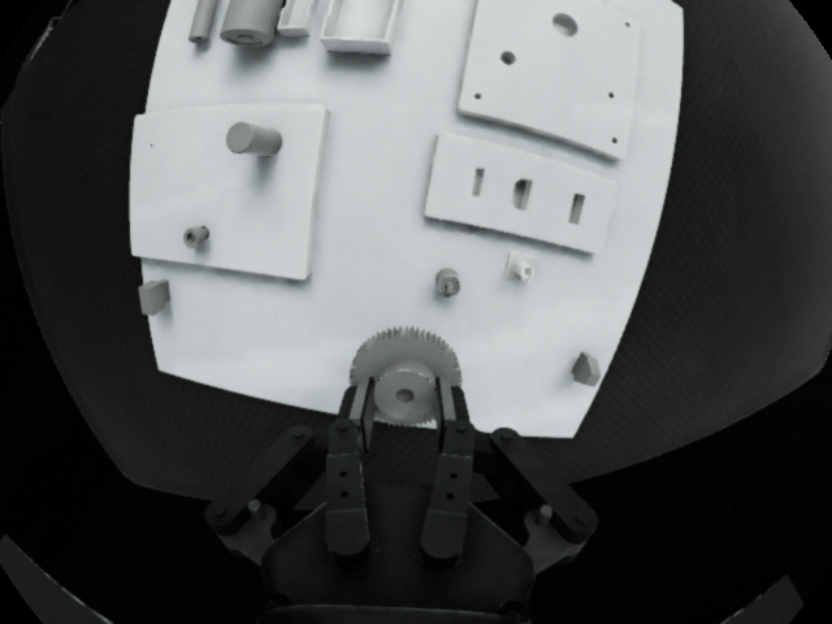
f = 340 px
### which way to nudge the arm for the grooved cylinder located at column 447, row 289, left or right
Right

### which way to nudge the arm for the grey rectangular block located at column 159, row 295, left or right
Left

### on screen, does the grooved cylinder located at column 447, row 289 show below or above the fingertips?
Above

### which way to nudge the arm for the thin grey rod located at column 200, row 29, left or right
Left

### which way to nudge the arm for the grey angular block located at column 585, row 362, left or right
Right

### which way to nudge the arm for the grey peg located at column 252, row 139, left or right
Left

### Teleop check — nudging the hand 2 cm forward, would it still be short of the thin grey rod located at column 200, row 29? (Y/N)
Y

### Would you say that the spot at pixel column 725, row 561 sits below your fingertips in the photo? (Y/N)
Y

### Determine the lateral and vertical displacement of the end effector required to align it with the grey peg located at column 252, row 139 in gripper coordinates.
Left by 7.1 cm, up by 13.2 cm

